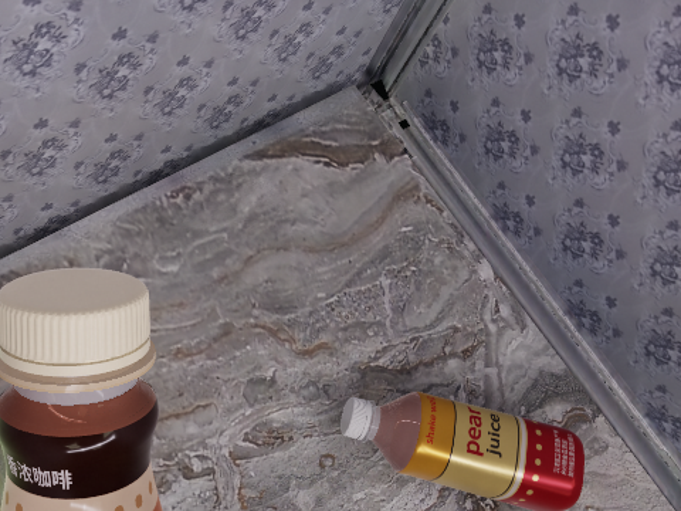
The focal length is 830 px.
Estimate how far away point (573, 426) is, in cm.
70.8
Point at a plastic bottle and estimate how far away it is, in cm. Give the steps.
Position in the image: (484, 463)
Endpoints: (368, 424), (584, 478)
Size in pixels = sqrt((584 - 368)^2 + (478 - 424)^2) = 223 px
True size: about 16.5 cm
Distance = focal length * true size / size in pixels = 830 * 16.5 / 223 = 61.4 cm
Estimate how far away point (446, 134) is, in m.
0.834
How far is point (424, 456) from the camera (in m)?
0.615
